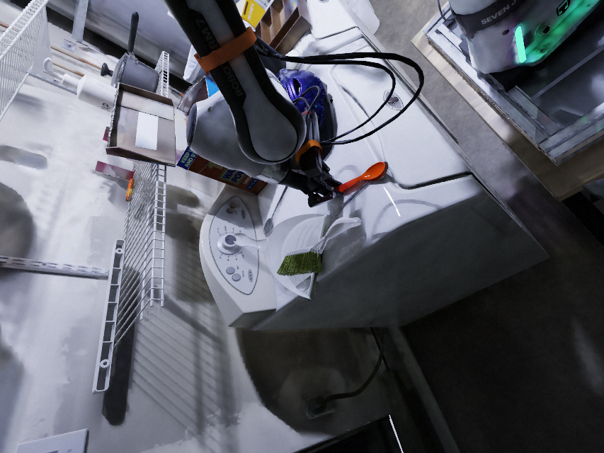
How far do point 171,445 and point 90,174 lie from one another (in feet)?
3.010

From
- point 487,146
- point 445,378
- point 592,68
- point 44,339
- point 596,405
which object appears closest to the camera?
point 592,68

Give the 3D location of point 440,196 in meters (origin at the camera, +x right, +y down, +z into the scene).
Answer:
(0.274, -0.059, 0.524)

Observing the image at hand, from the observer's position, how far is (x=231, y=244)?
0.813 meters

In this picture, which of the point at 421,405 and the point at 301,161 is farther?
the point at 421,405

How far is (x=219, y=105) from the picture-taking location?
1.436ft

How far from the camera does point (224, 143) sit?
45.7 centimetres

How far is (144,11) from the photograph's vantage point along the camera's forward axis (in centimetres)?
137.7

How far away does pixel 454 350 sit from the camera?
1.182 metres

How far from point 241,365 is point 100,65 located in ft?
5.209

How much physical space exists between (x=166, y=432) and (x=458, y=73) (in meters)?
1.153

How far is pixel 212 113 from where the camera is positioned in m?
0.439

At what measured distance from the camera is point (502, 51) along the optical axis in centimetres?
47.5

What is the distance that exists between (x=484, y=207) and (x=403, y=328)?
1020 millimetres

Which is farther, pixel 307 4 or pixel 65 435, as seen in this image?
pixel 307 4

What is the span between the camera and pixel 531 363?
975 millimetres

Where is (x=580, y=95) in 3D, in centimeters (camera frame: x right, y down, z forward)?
(48.8, -22.7, 44.9)
